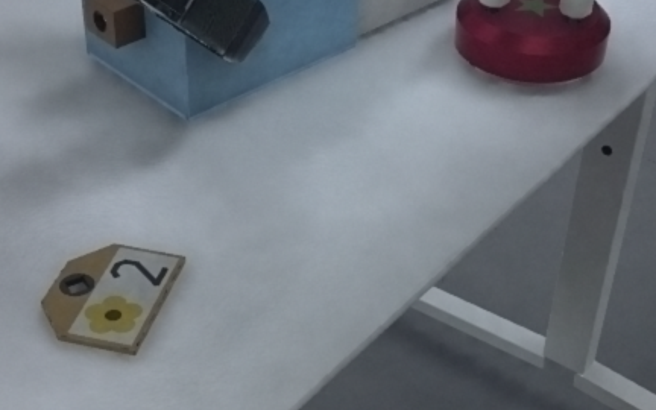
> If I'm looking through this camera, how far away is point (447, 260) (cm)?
47.1
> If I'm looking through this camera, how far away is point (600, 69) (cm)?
59.1
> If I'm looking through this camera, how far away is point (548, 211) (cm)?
180.9
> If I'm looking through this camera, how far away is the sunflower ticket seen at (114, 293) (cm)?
44.4
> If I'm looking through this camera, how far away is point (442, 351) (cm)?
156.2
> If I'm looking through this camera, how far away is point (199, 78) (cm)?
53.3
